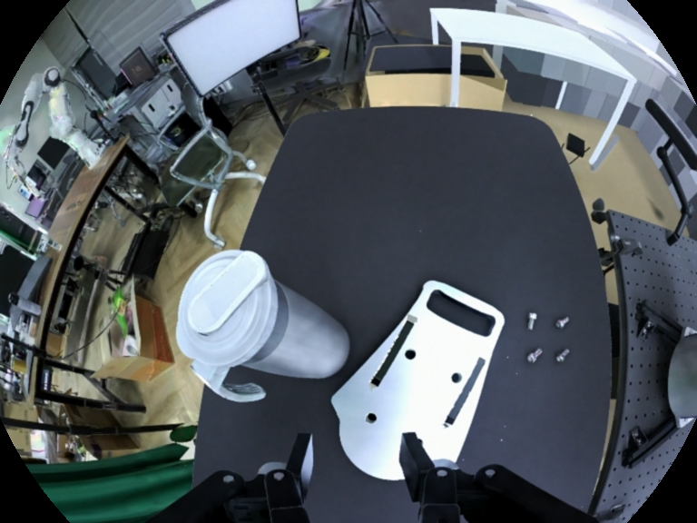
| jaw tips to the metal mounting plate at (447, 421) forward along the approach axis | 16.8 cm |
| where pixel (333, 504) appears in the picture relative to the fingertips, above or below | Below |
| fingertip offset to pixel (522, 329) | Right by 25.0 cm, up by 2.3 cm, forward by 19.9 cm |
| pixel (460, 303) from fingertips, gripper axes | Right by 15.2 cm, up by 6.5 cm, forward by 21.9 cm |
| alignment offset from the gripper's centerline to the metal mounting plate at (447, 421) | Right by 12.2 cm, down by 8.6 cm |
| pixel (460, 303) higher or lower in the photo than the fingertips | Higher |
